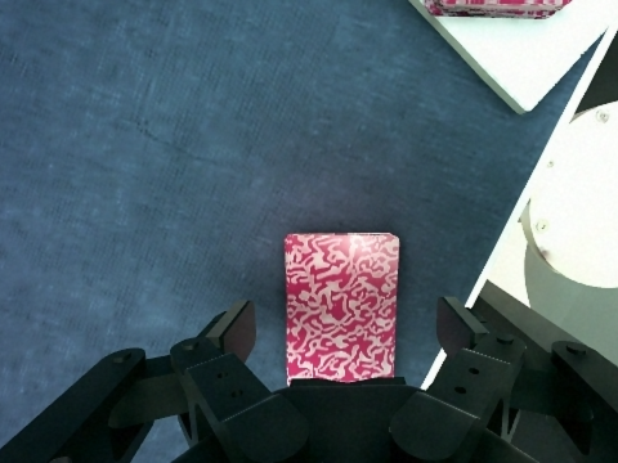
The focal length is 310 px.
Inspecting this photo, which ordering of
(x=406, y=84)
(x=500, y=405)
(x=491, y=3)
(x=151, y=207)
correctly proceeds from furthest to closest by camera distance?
(x=151, y=207), (x=406, y=84), (x=491, y=3), (x=500, y=405)

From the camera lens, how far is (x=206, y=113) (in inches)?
6.48

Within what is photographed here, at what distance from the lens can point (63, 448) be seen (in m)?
0.069

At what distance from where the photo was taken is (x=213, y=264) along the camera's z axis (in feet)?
0.583

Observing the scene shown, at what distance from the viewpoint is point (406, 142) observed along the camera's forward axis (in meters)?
0.156

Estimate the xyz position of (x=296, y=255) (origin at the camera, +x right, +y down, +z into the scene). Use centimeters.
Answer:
(-0.5, 1.2, 16.1)

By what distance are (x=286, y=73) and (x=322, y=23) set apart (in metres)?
0.029

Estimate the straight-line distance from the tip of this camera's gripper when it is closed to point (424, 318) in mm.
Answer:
53

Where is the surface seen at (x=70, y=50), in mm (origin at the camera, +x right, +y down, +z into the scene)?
(-116, -89, 167)

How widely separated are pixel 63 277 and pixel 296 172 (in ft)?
0.466

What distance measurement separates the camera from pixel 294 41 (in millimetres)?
154

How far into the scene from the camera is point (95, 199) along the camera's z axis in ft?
0.585

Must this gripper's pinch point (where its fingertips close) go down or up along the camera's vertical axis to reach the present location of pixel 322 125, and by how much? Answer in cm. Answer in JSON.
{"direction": "up", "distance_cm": 9.4}

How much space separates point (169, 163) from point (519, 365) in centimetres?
17.5

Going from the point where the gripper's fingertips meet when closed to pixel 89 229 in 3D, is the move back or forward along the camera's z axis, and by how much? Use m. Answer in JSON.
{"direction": "forward", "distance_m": 0.031}

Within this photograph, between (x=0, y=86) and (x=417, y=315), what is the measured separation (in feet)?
0.810

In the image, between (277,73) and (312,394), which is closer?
(312,394)

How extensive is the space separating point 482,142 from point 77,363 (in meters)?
0.258

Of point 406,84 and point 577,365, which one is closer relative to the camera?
point 577,365

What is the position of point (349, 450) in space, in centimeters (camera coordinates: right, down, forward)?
(0.8, 4.3, 6.1)

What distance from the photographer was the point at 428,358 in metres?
0.174

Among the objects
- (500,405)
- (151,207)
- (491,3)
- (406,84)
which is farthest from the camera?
(151,207)

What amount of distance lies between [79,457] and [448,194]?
165 millimetres

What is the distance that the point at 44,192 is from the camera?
0.180 meters

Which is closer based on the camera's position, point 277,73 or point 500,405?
point 500,405

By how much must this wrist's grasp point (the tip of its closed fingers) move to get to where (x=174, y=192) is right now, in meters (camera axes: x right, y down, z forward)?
(-0.089, -0.060, 0.023)

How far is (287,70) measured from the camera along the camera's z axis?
0.515ft
